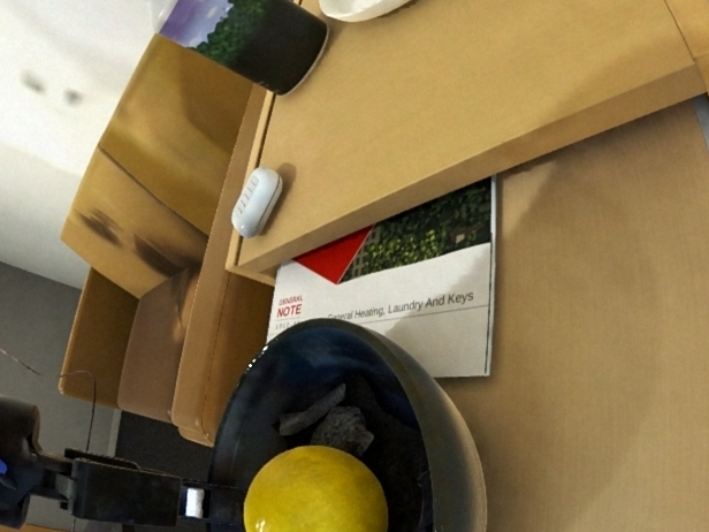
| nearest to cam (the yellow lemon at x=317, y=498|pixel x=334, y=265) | the yellow lemon at x=317, y=498 |
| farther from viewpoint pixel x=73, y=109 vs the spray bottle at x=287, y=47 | pixel x=73, y=109 |
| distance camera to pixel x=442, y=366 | 237 mm |
